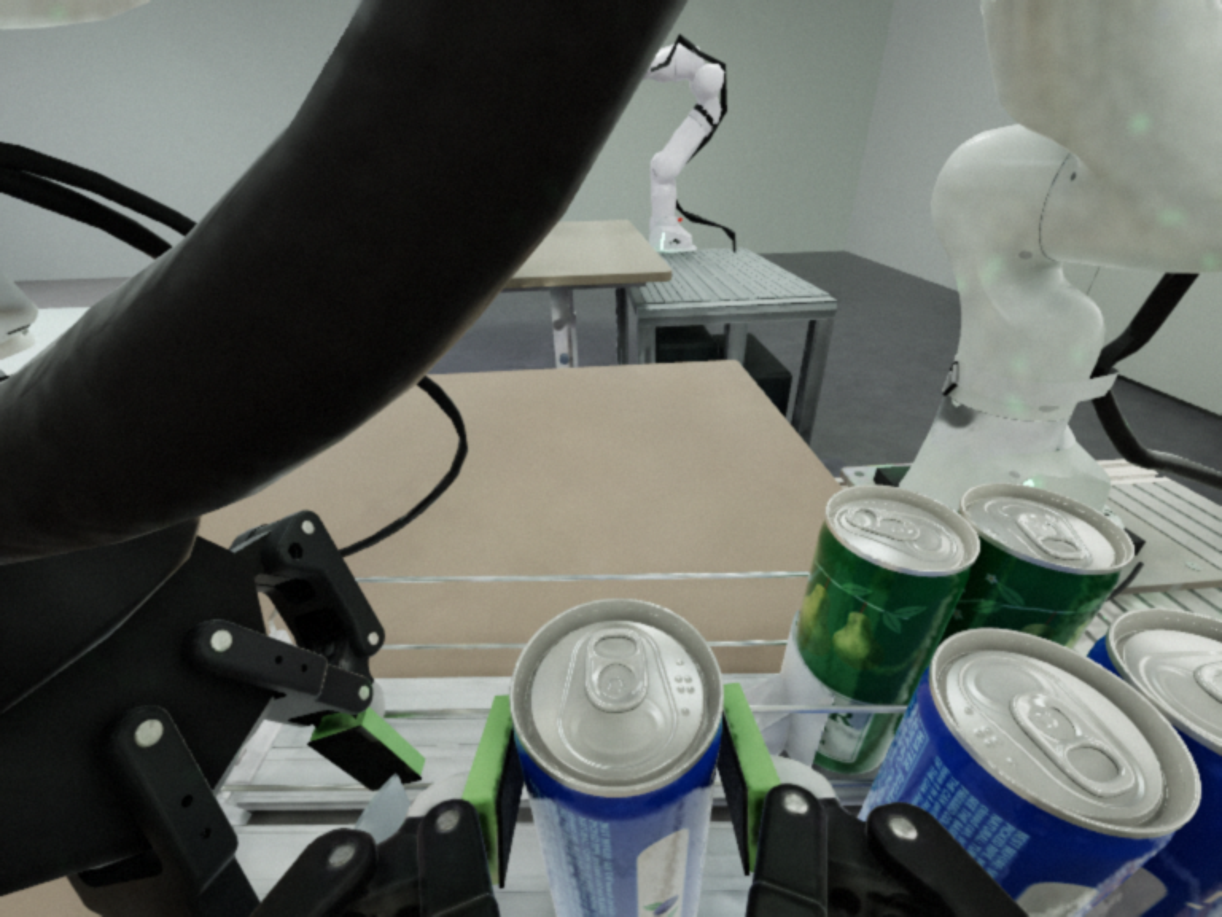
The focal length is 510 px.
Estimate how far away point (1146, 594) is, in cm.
51.7
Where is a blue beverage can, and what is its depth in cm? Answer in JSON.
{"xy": [651, 699], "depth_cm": 12.1}
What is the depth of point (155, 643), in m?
0.12
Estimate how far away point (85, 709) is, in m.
0.11
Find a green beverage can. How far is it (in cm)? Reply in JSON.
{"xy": [875, 624], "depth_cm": 18.5}
